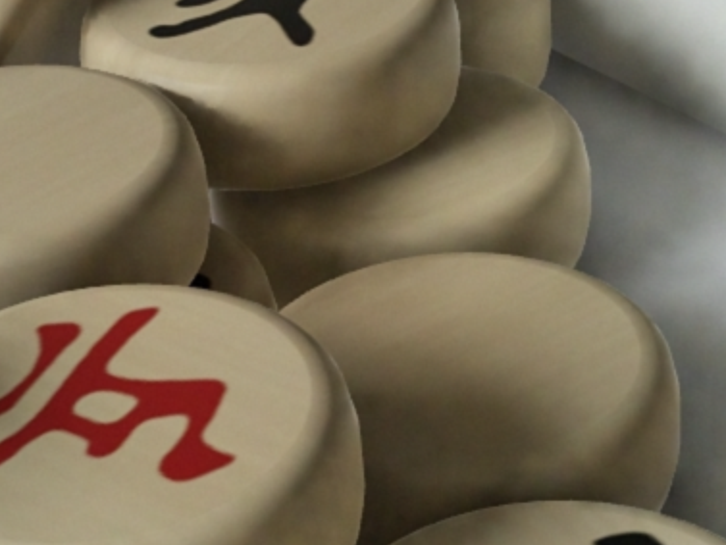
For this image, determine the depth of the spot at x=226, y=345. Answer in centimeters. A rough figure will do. approx. 20 cm
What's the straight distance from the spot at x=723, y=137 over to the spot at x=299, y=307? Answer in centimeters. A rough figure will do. approx. 8 cm
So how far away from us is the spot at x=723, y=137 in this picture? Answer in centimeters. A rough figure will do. approx. 30 cm
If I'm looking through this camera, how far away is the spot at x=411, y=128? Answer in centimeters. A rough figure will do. approx. 26 cm
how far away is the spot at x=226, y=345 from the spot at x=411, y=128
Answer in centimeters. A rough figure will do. approx. 6 cm
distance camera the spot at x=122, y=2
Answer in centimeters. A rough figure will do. approx. 27 cm
